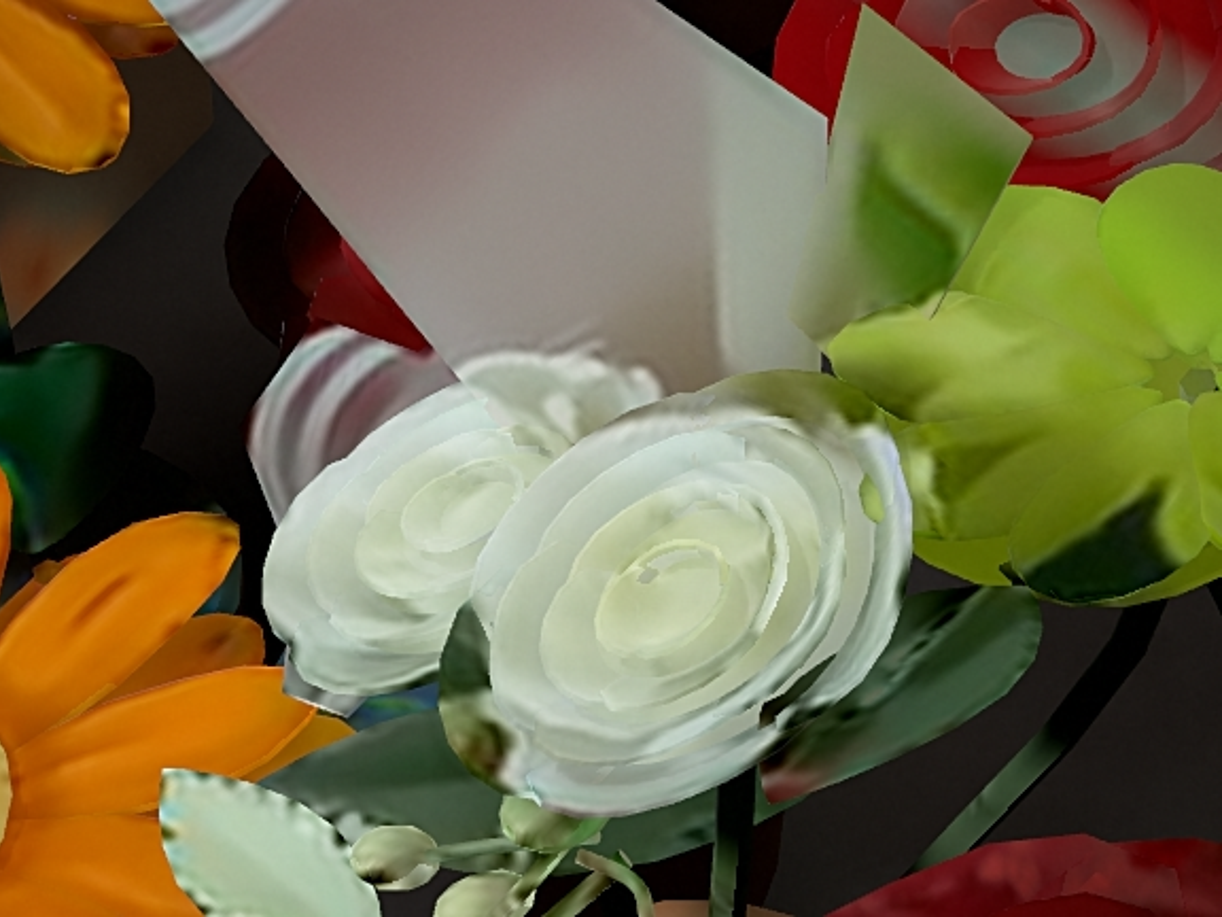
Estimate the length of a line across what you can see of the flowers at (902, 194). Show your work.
Real size ≈ 1.7 cm
Edge pixels: (827, 176), (989, 216)
Apparent size = √((989 - 827)² + (216 - 176)²) = 167 px
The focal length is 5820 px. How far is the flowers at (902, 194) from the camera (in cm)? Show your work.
Depth = focal length × real size / apparent size = 5820 × 1.7 / 167 = 59.2 cm
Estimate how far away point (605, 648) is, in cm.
53.3
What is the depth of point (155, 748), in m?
0.605
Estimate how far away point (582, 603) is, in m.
0.539
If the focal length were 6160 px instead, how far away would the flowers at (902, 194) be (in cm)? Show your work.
Depth = focal length × real size / apparent size = 6160 × 1.7 / 167 = 62.7 cm
